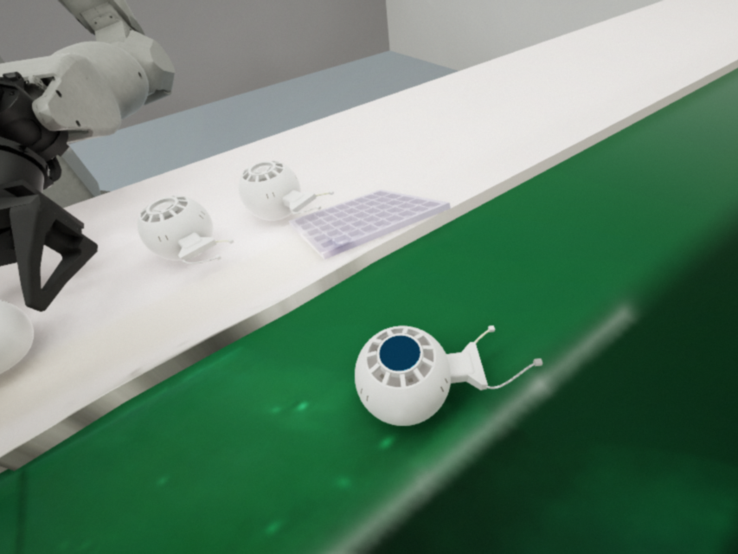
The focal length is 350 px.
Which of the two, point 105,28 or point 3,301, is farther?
point 105,28

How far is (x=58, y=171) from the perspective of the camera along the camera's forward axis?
0.41m

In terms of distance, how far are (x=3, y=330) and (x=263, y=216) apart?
0.22 m

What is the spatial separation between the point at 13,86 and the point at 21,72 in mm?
66

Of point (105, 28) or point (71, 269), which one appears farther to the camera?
point (105, 28)

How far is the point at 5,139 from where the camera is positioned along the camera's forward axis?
343 millimetres

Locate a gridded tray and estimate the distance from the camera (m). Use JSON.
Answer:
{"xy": [336, 223], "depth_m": 0.379}

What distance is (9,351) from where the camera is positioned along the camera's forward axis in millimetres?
292

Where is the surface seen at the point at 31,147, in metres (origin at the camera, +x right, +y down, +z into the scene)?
(-0.340, -0.131, 0.384)

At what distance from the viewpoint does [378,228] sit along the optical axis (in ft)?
1.18

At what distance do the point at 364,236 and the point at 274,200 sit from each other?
0.10 meters

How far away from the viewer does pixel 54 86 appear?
395 millimetres

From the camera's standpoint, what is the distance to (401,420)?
0.22 m

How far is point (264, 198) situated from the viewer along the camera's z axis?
37.0 cm

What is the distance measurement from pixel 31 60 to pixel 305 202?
36.8 centimetres

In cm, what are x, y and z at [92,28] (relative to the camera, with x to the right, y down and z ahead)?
(-50.5, -45.5, 68.8)

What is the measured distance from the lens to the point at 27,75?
0.40 metres

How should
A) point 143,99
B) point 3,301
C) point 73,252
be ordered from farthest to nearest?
point 143,99, point 73,252, point 3,301

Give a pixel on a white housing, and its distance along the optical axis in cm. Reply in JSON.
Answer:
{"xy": [402, 389], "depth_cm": 20.8}
